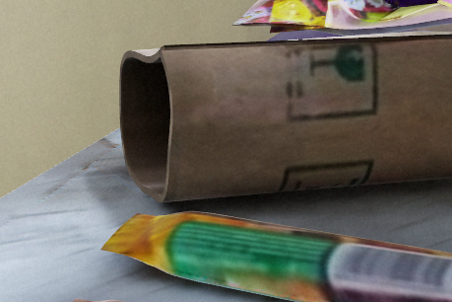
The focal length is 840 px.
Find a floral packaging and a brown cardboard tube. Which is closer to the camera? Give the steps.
Floral packaging: at (345, 2), depth ≈ 73.1 cm
Brown cardboard tube: at (263, 137), depth ≈ 30.0 cm
Comparison: 30.0 < 73.1
Closer: brown cardboard tube
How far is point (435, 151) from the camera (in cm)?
32.2
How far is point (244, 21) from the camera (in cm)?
71.0
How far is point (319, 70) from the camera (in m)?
0.304
